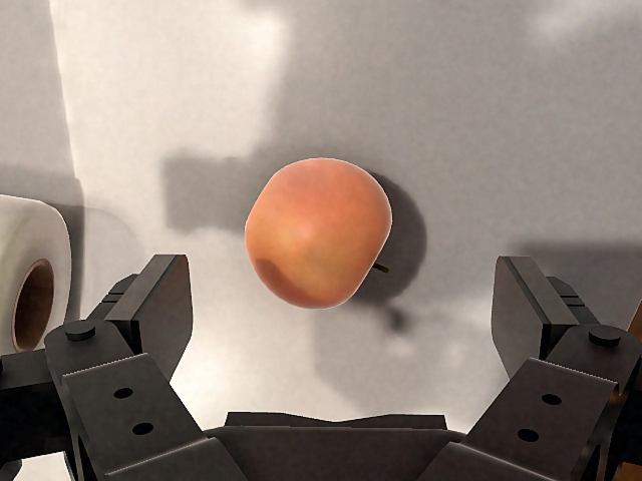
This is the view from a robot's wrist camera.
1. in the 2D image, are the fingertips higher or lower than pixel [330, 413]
higher
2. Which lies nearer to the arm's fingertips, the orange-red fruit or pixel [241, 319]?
the orange-red fruit
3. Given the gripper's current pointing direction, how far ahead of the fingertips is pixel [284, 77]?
~7.1 centimetres
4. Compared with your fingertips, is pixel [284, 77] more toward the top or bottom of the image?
top
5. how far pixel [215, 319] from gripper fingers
~9.7 centimetres
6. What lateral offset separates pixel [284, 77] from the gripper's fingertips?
2.0 centimetres to the left
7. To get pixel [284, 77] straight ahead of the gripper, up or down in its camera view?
up
